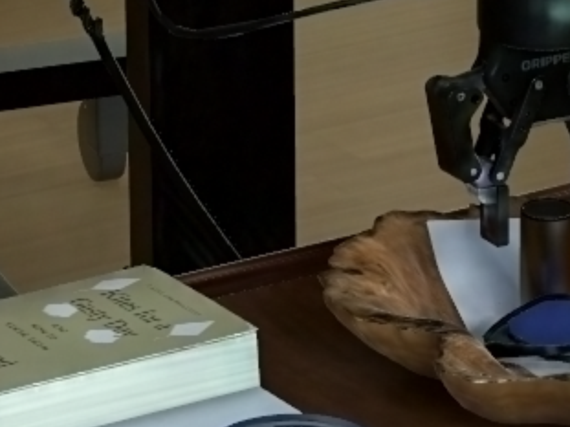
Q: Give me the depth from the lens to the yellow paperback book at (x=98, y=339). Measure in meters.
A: 3.04
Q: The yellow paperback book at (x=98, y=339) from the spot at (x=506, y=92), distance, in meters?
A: 0.27
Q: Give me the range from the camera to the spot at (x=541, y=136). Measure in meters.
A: 4.68
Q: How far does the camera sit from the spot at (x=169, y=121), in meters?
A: 3.36
